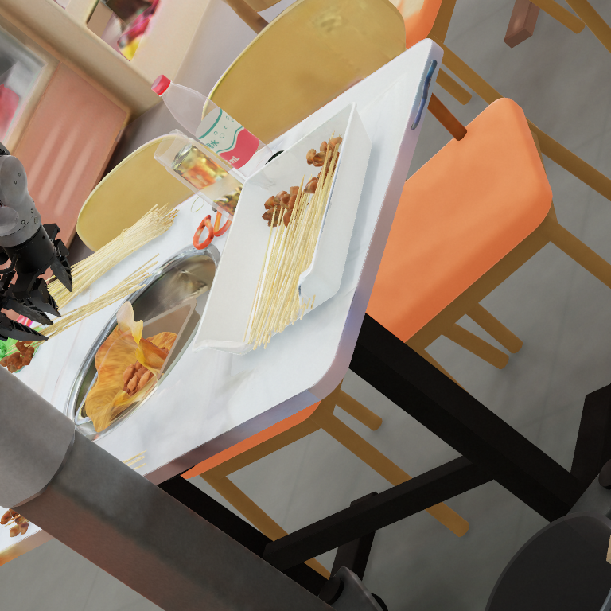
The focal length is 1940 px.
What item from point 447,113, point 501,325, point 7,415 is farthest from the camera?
point 501,325

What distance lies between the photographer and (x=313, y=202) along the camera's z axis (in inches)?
110.84

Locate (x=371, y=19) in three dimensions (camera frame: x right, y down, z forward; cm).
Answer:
(11.2, -48.8, 330.5)

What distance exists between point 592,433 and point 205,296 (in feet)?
2.297

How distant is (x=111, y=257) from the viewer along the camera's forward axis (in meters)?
3.460

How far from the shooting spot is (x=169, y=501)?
108.15 inches

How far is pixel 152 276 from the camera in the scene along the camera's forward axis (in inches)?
130.17

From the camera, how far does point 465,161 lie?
3381 mm

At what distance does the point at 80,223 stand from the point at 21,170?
86.2 centimetres

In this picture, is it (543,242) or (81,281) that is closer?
(543,242)

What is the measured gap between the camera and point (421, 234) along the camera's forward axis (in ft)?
10.959

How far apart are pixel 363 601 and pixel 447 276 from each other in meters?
0.592

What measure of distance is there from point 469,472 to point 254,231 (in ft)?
1.862

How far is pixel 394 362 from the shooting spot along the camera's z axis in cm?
301.4

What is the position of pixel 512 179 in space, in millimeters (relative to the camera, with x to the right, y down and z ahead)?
(342, -208, 3200)

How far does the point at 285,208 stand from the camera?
9.716ft

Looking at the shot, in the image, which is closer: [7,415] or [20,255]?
[7,415]
